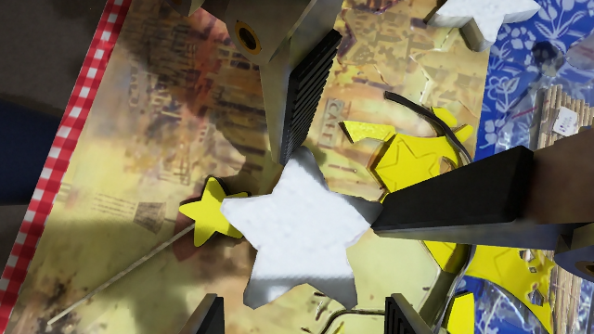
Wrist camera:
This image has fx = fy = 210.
Are the camera and the yellow foam star at (x=213, y=226) less than 0.1 m apart? Reply YES or NO.
NO
I'd like the distance from the camera to the small yellow foam scrap at (x=380, y=134). Reply in plain English.
The picture puts the small yellow foam scrap at (x=380, y=134) at a depth of 0.169 m.
What distance is the yellow foam scrap sheet at (x=512, y=271) from the camera at? Reply in plain English.
The estimated depth of the yellow foam scrap sheet at (x=512, y=271) from the camera is 0.151 m.
Quick one: the spot at pixel (x=146, y=25) nearer the lens than the white star at (x=304, y=251)? Reply YES or NO.
NO
In the actual world, the yellow foam star at (x=213, y=226) is how far from the small yellow foam scrap at (x=380, y=134)? Reply in plain English.
distance from the yellow foam star at (x=213, y=226) to the small yellow foam scrap at (x=380, y=134) is roughly 0.146 m
What depth does the camera see the long black strip at (x=395, y=98) at? Reply in plain English.
The distance from the camera to the long black strip at (x=395, y=98) is 0.174 m.
